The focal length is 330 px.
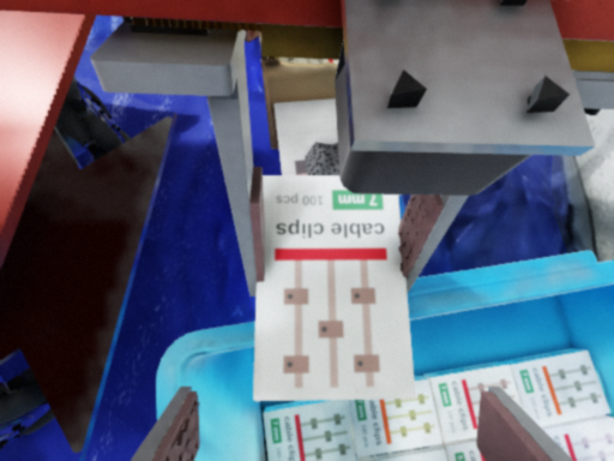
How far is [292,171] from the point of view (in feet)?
1.172

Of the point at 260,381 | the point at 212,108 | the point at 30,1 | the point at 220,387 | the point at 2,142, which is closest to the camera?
the point at 30,1

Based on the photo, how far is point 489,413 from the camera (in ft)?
0.318

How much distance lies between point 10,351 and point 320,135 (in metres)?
0.351

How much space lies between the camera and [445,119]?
0.119ft

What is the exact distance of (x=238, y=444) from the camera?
28.7 cm

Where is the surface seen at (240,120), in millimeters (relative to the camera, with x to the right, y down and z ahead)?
(-16, -27, 81)

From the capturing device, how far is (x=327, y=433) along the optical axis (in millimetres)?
366

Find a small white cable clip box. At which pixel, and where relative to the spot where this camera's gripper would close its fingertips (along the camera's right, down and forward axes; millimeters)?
(302, 312), offset (-12, -26, 29)

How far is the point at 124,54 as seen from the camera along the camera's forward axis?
0.209ft

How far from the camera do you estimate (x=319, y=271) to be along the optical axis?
0.138 meters

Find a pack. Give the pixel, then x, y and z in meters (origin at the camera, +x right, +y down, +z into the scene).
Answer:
[535,377], at (0.262, 0.169, 0.382)

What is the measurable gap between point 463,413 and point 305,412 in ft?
0.581

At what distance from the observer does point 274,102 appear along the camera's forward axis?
380mm

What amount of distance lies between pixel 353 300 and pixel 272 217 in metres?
0.048

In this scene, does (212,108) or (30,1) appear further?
(212,108)

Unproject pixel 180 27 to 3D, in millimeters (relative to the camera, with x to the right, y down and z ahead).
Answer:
(-27, -43, 71)

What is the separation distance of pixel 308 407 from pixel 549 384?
27.7 cm

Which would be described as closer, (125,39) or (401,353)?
(125,39)
